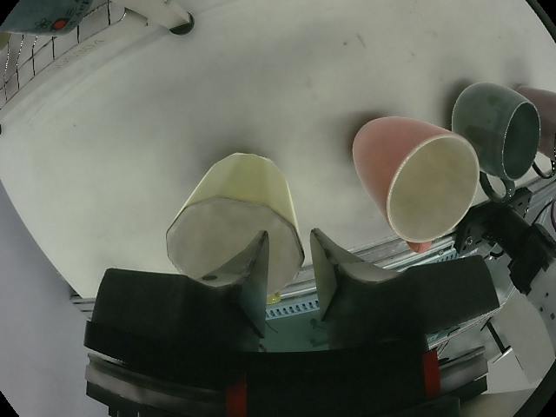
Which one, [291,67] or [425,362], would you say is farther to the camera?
[291,67]

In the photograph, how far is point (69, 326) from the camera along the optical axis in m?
0.341

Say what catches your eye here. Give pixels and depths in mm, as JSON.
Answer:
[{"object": "dark grey green cup", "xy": [506, 122], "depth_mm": 111}, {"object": "silver dish rack", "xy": [137, 16], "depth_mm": 94}, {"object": "pink cup", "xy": [437, 180], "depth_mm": 168}]

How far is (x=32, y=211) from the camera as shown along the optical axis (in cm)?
23.9

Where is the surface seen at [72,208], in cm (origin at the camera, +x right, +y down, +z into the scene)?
(-30.1, 0.1, 24.0)

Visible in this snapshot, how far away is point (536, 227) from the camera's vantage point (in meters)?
0.170

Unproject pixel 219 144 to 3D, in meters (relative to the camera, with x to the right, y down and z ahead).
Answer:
(-0.057, -0.062, 0.211)

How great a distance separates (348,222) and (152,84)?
26.1 cm

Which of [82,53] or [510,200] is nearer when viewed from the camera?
[82,53]

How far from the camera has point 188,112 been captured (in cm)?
19.3

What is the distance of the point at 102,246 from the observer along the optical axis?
0.275 meters

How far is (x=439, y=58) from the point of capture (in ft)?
0.528

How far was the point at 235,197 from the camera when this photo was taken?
0.369 ft

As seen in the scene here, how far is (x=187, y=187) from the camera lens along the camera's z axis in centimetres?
23.3

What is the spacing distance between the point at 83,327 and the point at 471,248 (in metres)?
0.859

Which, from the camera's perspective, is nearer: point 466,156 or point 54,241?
point 466,156

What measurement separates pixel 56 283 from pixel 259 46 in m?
0.643

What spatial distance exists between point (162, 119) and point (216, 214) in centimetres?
11.0
